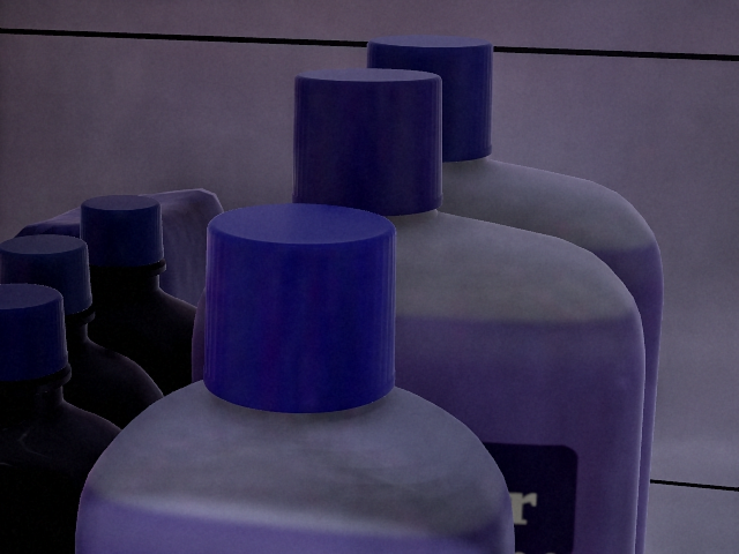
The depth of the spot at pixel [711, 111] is 60.8cm.
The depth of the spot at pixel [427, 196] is 34.9cm.
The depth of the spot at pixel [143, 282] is 46.8cm.
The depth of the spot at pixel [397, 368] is 34.3cm.
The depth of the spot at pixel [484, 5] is 61.7cm.
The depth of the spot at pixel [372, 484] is 26.4cm.
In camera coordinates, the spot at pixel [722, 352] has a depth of 63.4cm.
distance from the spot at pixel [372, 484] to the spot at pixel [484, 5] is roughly 39.1cm
